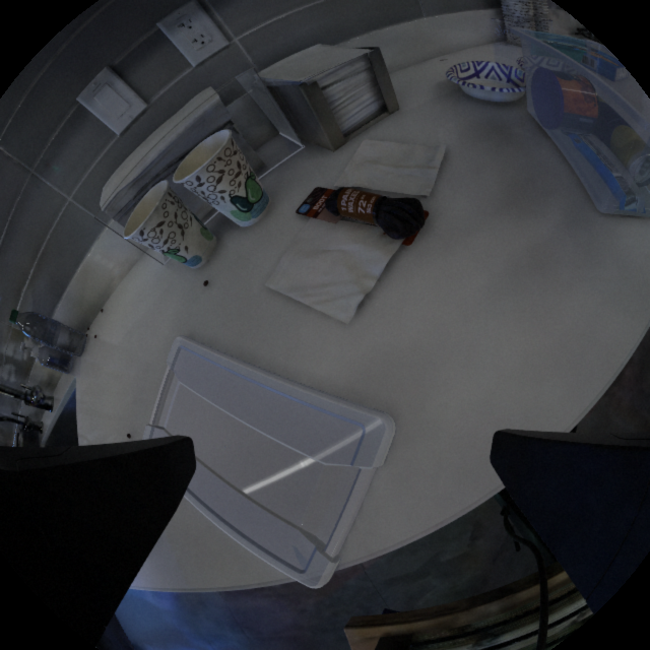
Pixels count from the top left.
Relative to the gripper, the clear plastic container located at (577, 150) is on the right.
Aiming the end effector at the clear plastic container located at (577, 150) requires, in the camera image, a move up.
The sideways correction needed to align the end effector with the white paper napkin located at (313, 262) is 0.018 meters left.
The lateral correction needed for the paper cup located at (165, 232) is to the left.
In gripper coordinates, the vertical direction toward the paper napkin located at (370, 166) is up.
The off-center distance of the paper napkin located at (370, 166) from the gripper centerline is 0.048 meters right.
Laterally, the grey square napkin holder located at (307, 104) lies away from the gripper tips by 0.028 meters left.
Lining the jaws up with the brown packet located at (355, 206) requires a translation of 0.023 meters right and 0.155 meters up.
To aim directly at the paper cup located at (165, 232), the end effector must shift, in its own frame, up.
